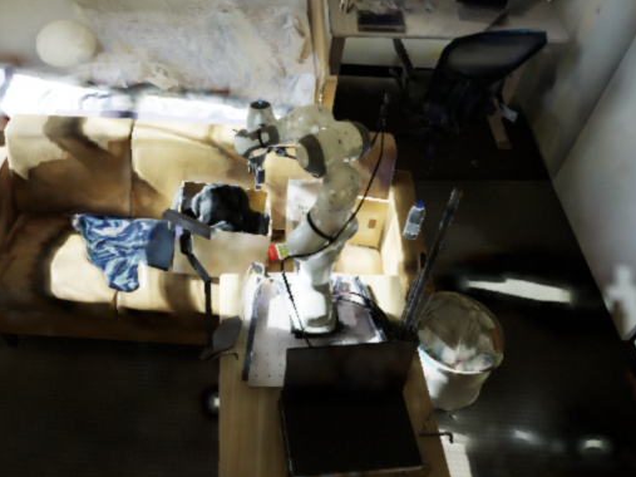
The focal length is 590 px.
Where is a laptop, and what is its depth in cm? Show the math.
Position in the image: (371, 434)
Endpoints: (347, 344), (356, 474)
Span in the image = √((356 - 347)² + (474 - 344)²) = 130 px
Actual span ≈ 36.4 cm
Depth = focal length · actual span / span in the image = 590 · 36.4 / 130 = 165.2 cm
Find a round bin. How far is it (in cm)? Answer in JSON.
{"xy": [449, 382], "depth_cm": 247.6}
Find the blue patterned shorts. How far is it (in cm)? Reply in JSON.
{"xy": [119, 255], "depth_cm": 260.4}
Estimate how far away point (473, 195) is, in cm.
362.1
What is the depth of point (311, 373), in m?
1.671
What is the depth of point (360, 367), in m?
1.673
